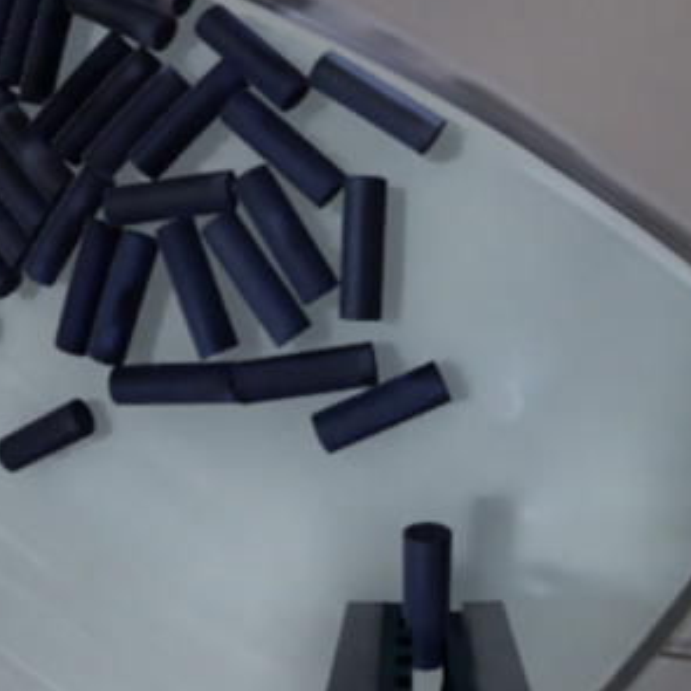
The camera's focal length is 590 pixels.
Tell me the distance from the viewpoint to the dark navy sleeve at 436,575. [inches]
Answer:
3 in.
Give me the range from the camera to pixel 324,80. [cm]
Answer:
8 cm.
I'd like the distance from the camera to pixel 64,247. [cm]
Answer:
9 cm.
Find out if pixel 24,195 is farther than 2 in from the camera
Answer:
Yep.
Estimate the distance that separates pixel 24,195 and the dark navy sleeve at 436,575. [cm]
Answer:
8 cm.
